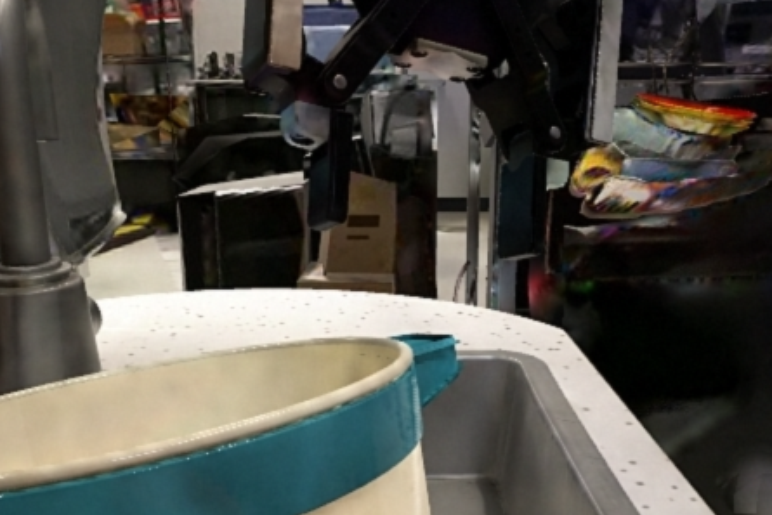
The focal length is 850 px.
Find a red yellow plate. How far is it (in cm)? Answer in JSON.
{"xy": [700, 106], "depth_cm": 107.8}
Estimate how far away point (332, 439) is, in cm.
14.6
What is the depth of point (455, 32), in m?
0.298
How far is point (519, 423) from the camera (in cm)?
42.4
